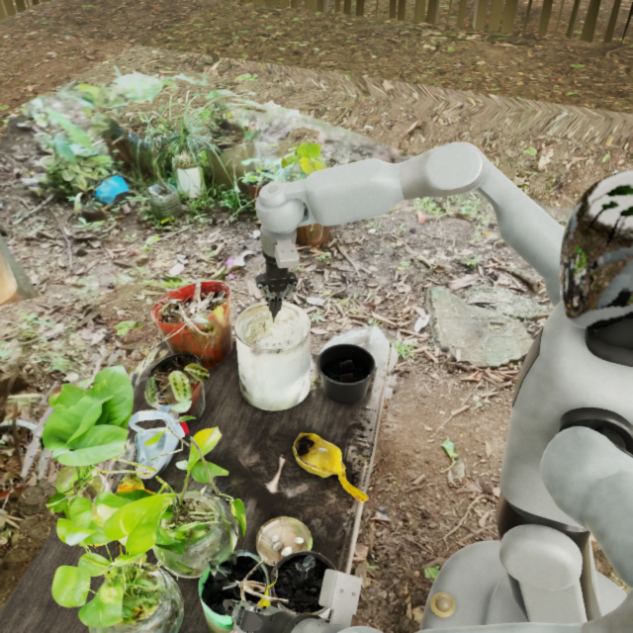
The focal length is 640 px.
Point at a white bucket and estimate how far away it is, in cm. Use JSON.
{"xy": [261, 380], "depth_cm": 151.1}
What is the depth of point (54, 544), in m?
1.32
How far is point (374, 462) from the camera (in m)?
2.31
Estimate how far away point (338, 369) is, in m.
1.62
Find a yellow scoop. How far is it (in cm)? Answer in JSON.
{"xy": [314, 461], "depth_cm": 145.7}
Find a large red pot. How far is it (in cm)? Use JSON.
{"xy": [205, 326], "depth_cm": 161.1}
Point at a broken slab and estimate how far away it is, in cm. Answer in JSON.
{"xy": [499, 331], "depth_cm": 284.6}
